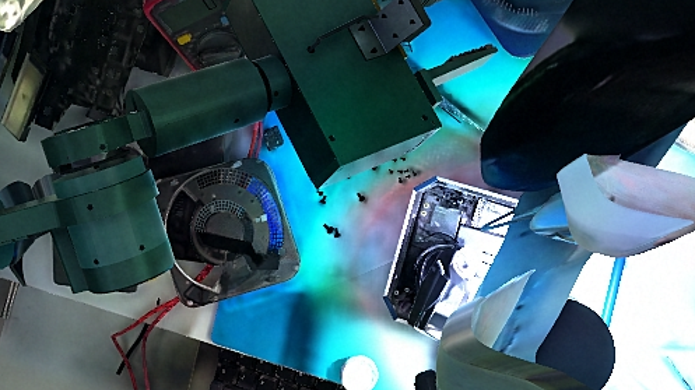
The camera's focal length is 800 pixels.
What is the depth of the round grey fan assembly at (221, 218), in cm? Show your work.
Real size ≈ 11.8 cm
Opposite edges: (206, 167), (243, 293)
Size in the image = sqrt((243 - 206)^2 + (293 - 167)^2) = 131 px
Depth = focal length * real size / size in the image = 800 * 11.8 / 131 = 72.1 cm
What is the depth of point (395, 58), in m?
0.55
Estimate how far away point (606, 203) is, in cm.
39.2
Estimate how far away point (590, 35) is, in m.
0.43
